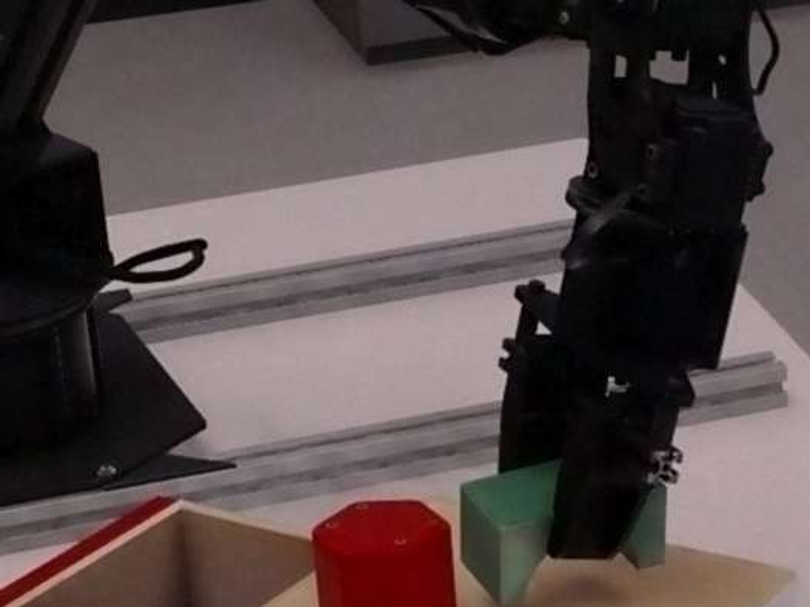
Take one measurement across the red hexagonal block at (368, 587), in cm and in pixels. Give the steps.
Actual size: about 4.3 cm
Edge pixels: (317, 592), (453, 581)
Size in the image = sqrt((453 - 317)^2 + (592 - 581)^2) = 136 px
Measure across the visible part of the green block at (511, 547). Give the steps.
Actual size: about 4.2 cm
Edge pixels: (511, 471), (511, 603)
Size in the image = 603 - 471 = 132 px
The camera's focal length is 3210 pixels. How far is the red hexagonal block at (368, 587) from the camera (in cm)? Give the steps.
Depth = focal length * actual size / size in the image = 3210 * 4.3 / 136 = 101.5 cm
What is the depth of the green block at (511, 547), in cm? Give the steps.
Depth = focal length * actual size / size in the image = 3210 * 4.2 / 132 = 102.1 cm
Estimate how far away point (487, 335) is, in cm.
152.6
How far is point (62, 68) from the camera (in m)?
1.275
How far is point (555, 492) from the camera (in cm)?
100.2
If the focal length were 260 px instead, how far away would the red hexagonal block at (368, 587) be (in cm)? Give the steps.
Depth = focal length * actual size / size in the image = 260 * 4.3 / 136 = 8.2 cm
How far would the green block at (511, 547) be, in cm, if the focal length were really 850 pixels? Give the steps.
Depth = focal length * actual size / size in the image = 850 * 4.2 / 132 = 27.0 cm
